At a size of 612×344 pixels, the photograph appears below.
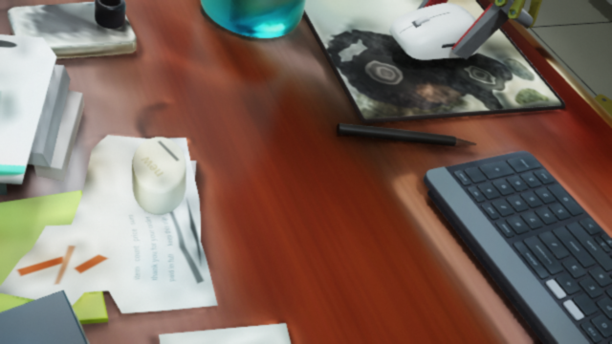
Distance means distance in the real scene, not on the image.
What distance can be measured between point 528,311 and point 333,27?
0.350 metres

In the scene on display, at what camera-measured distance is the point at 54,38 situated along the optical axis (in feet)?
1.663

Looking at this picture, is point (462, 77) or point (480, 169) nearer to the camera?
point (480, 169)

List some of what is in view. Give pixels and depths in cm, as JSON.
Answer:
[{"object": "white computer mouse", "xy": [430, 28], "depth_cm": 58.9}, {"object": "white papers", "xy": [124, 254], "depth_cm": 39.4}]

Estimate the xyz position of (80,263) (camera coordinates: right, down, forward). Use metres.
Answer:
(-0.141, 0.057, 0.380)

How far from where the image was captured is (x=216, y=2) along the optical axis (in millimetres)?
569

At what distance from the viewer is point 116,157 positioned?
449 mm

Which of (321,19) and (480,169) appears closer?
(480,169)

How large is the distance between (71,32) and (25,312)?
28.5 cm

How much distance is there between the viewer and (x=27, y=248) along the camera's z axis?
0.381 metres

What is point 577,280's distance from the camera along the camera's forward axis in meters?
0.457

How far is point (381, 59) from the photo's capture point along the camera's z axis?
61.4 centimetres

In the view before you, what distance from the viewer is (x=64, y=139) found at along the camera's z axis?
0.436m

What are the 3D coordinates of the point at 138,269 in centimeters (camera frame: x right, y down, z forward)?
(-10.7, 6.3, 38.8)

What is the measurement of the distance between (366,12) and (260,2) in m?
0.158

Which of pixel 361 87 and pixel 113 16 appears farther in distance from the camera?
pixel 361 87

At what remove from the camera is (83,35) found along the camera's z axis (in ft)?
1.702

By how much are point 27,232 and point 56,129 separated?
8.4cm
